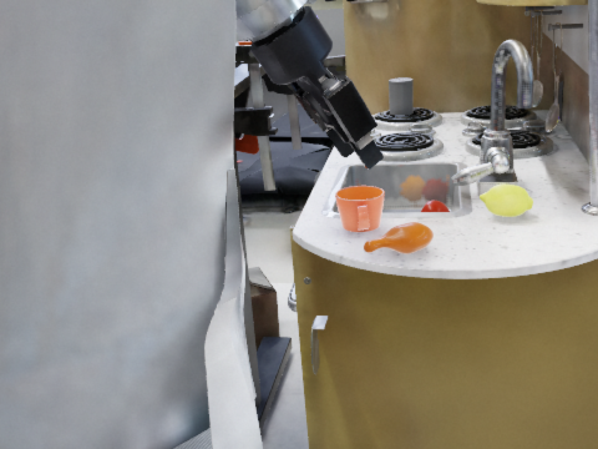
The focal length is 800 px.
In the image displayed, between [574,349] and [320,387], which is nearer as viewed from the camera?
[574,349]

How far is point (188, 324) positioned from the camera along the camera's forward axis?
0.688 meters

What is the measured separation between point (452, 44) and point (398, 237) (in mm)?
750

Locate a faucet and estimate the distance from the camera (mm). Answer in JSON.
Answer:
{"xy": [495, 124], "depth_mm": 1035}

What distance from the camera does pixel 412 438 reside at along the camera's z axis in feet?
3.502

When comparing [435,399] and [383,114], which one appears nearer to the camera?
[435,399]

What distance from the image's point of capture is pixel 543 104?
1.492m

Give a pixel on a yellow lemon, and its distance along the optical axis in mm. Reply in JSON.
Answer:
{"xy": [520, 201], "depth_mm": 926}

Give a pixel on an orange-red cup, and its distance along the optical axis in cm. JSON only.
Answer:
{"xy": [358, 210], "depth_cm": 90.4}

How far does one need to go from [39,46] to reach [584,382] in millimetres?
789

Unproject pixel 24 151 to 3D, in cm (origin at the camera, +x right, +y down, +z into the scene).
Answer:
(-17.8, -4.7, 52.6)

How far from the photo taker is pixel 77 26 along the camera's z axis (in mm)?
487

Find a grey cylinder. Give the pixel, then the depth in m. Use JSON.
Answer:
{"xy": [398, 89], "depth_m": 1.426}

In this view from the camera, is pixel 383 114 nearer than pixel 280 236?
Yes

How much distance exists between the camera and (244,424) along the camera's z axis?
643 mm

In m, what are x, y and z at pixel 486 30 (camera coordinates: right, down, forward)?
(0.345, -0.356, 1.465)

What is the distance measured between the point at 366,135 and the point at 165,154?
0.888 feet

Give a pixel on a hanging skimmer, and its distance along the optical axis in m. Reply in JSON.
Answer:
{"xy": [537, 92], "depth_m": 1.257}

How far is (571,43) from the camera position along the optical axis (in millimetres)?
1123

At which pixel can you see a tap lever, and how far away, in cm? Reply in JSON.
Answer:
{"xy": [475, 172], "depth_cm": 101.3}

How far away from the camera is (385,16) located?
148.7cm

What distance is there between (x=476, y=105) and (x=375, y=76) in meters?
0.199

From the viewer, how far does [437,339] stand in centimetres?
101.2
